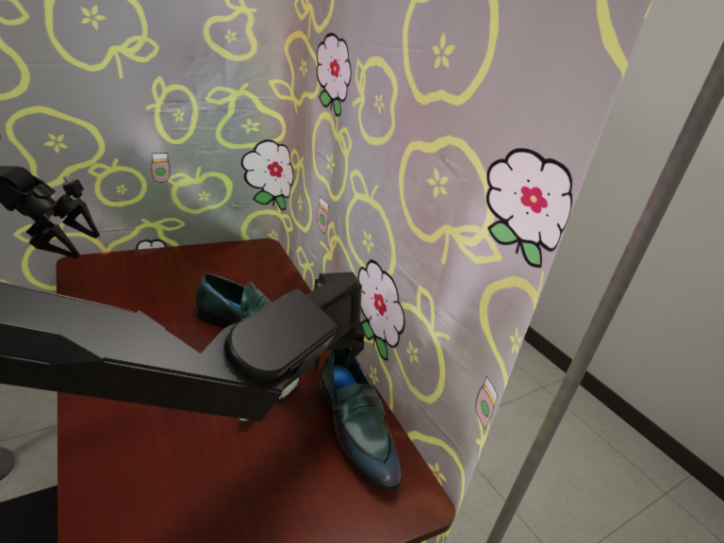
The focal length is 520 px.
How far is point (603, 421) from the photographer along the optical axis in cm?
221.0

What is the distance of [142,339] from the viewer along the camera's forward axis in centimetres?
55.0

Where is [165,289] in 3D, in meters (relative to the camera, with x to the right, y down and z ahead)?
(-0.496, 0.046, 1.304)

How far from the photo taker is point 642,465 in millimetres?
2034

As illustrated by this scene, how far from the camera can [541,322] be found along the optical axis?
253.9cm

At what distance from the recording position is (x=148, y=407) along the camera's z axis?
98.1 centimetres

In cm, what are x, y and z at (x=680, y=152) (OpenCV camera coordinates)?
(34.5, -13.0, 56.1)

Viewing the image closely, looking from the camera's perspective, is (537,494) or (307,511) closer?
(307,511)

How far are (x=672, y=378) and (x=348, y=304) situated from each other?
70.65 inches

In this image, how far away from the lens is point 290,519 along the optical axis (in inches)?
32.77

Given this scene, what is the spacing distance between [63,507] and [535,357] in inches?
85.35

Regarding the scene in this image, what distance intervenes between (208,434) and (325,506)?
0.840ft

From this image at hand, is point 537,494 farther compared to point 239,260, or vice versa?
point 537,494

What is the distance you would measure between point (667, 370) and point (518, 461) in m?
0.707

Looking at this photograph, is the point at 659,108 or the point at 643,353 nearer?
the point at 659,108

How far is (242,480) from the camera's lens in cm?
88.0

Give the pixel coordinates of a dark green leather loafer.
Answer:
[345,389]

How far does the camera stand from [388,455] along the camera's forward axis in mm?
908
